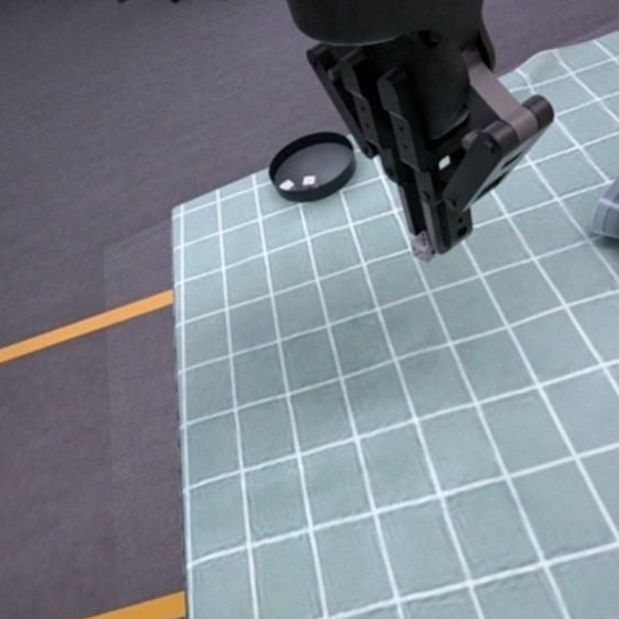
Prompt: In this picture, how far from the camera is the black round dice tray at (316, 161)?
Response: Roughly 55 centimetres from the viewpoint.

Prompt: In this image, which is closer: the spot at (487, 158) or the spot at (191, 304)?
Response: The spot at (487, 158) is closest.

Prompt: Compute the depth of the spot at (544, 481) in camera coordinates.
Response: About 31 centimetres.

